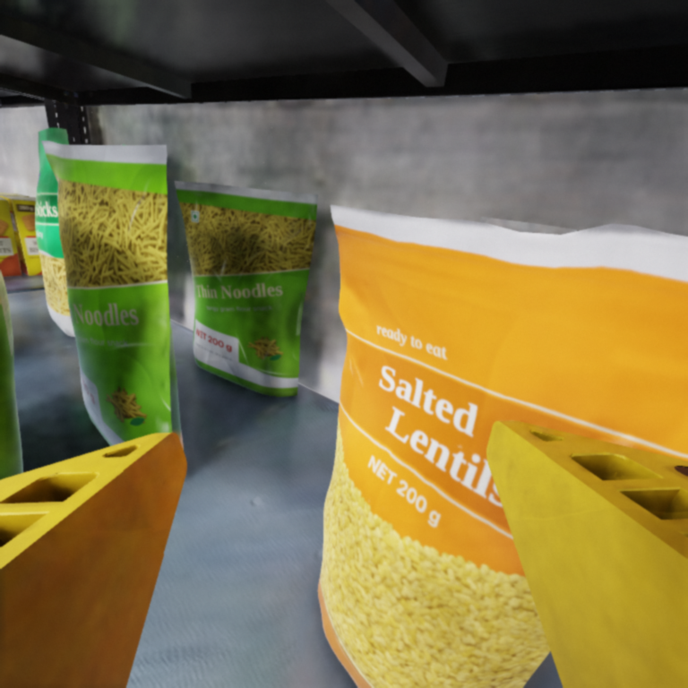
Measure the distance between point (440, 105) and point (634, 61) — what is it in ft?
0.522

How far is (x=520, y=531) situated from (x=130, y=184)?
0.295m

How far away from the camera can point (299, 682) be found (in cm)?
20.2

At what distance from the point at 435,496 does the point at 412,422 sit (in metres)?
0.037

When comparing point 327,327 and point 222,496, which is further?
point 327,327

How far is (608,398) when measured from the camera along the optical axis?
110mm

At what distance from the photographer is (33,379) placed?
441mm

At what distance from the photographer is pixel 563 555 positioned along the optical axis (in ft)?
0.223

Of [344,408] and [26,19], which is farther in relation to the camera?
[26,19]

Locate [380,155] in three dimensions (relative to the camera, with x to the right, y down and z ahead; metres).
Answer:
(0.042, -0.216, 0.403)

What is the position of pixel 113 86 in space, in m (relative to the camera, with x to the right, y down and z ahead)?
(-0.383, -0.427, 0.584)

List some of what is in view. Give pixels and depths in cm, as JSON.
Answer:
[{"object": "green noodle bag", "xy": [225, 240], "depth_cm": 44.2}]

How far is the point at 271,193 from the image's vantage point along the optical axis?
41.0 cm

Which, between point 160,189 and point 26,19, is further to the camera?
point 26,19

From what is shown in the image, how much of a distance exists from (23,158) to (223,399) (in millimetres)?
1091

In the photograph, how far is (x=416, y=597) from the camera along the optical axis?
16.2 centimetres

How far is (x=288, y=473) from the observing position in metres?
0.349

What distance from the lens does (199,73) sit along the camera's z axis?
0.439 meters
